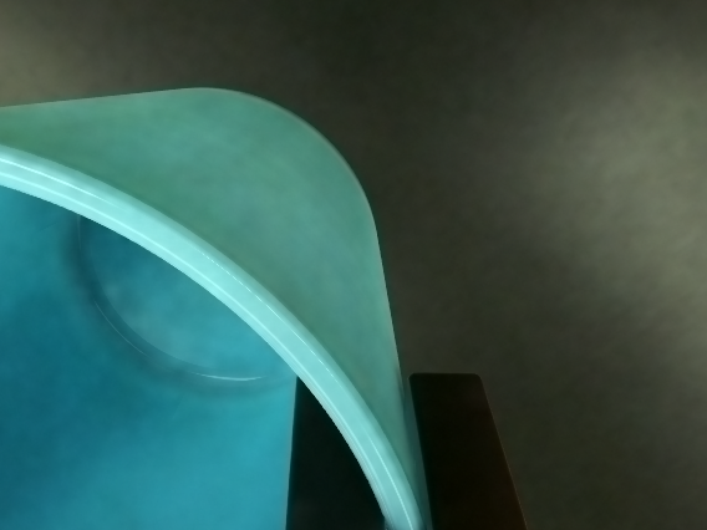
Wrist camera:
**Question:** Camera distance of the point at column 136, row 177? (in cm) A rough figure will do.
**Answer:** 6 centimetres or so.

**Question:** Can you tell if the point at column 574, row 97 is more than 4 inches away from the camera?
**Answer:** yes

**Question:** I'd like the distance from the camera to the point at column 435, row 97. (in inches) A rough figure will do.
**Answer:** It's roughly 8 inches from the lens.

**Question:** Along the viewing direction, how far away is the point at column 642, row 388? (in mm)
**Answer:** Approximately 219 millimetres.

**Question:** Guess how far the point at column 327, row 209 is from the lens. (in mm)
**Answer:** It's about 94 millimetres away.

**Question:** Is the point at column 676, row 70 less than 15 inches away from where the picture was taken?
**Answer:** yes

